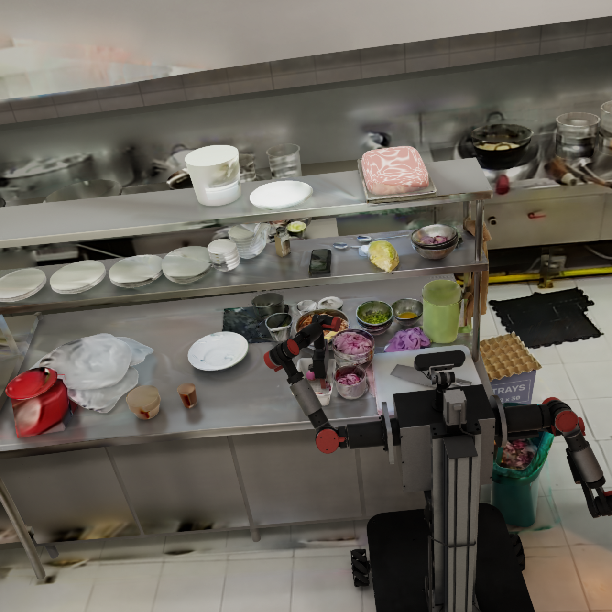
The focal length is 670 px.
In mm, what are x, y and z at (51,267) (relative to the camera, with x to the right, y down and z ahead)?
(-1054, -160, 2770)

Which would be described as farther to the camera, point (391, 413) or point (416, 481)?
point (391, 413)

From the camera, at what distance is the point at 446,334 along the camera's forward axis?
2.763 meters

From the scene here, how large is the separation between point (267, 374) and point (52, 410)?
854 mm

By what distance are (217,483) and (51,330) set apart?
3.753 ft

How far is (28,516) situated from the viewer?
2930 millimetres

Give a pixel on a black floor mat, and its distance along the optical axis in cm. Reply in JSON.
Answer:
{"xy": [528, 326], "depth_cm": 414.6}

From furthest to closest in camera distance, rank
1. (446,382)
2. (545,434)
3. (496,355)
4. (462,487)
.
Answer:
(496,355) > (545,434) > (446,382) > (462,487)

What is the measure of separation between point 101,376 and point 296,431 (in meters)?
0.815

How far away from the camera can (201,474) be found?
2787 mm

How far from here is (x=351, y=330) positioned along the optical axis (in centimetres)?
276.2

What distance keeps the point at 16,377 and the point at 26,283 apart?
0.380 metres

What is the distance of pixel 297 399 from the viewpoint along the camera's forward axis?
223.3cm

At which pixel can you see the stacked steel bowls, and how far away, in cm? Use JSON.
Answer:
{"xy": [431, 255], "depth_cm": 239.4}

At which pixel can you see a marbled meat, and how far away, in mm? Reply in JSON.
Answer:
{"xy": [393, 167], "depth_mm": 2326}

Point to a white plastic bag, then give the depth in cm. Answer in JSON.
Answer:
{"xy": [90, 363], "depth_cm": 270.6}

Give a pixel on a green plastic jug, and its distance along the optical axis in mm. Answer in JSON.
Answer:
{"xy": [439, 294], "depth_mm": 2828}

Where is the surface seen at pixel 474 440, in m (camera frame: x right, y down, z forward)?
(0.478, 0.380, 1.894)

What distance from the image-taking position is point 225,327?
3.073 m

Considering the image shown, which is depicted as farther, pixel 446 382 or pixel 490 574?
pixel 490 574

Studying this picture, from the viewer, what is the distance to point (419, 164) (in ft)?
7.624

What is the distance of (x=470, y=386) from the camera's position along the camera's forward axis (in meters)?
2.168
